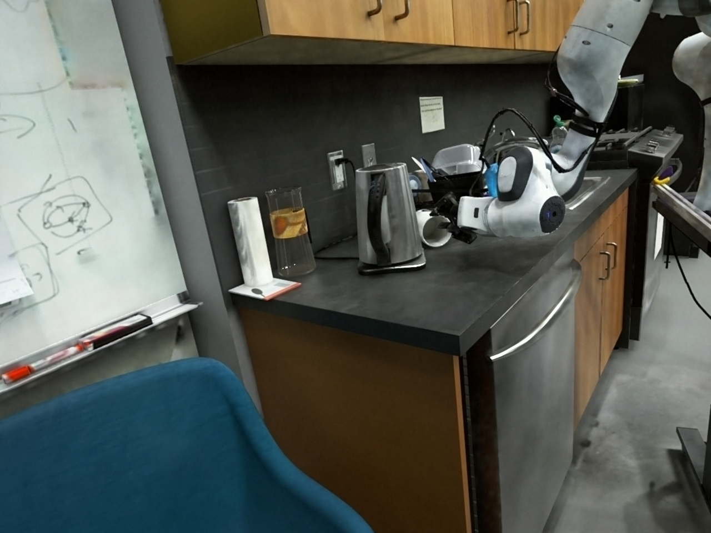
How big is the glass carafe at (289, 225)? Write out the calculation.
True size ≈ 22.9 cm
Endpoints: (283, 187), (298, 275)
Apparent size = √((298 - 283)² + (275 - 187)²) = 89 px
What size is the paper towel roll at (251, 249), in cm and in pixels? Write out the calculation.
True size ≈ 21.3 cm
Endpoints: (241, 198), (259, 286)
Apparent size = √((259 - 241)² + (286 - 198)²) = 90 px
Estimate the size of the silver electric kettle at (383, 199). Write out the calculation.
True size ≈ 23.6 cm
Endpoints: (379, 163), (392, 266)
Apparent size = √((392 - 379)² + (266 - 163)²) = 104 px
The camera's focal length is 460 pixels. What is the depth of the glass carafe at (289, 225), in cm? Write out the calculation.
Depth = focal length · true size / apparent size = 460 · 22.9 / 89 = 118.4 cm
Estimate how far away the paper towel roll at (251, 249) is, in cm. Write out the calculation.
Depth = focal length · true size / apparent size = 460 · 21.3 / 90 = 108.9 cm
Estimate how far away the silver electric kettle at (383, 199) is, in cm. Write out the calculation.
Depth = focal length · true size / apparent size = 460 · 23.6 / 104 = 104.4 cm
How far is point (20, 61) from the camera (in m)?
0.884
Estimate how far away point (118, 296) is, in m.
1.066
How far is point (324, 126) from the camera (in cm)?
133.0
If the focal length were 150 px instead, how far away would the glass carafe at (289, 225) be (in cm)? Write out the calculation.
Depth = focal length · true size / apparent size = 150 · 22.9 / 89 = 38.6 cm
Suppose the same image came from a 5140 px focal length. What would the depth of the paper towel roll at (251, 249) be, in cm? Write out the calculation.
Depth = focal length · true size / apparent size = 5140 · 21.3 / 90 = 1216.5 cm
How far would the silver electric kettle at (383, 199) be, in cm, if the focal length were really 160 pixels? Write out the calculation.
Depth = focal length · true size / apparent size = 160 · 23.6 / 104 = 36.3 cm
